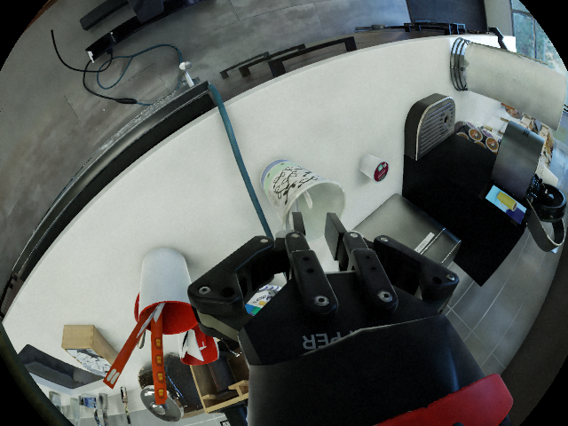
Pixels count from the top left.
wrist image vertical delta from the gripper's centerline to the black coffee maker at pixel 485,179 (millimeters; positive means up):
16
the black coffee maker at pixel 485,179 left-right relation to gripper:
right
measured fingertip distance to the blue cable at pixel 258,209 (millimeters):
119
the spot at 319,193 offset from gripper (L/R) (millimeters; use signs: + is right):
33
vertical error from the gripper's centerline to the spot at 493,231, wrist view (millimeters; use signs: + is up):
-70
the spot at 493,231 sideways distance from gripper (millimeters; positive means right):
395
the spot at 317,201 horizontal side vs hand:
right
the black coffee maker at pixel 485,179 distance to camera (millimeters):
320
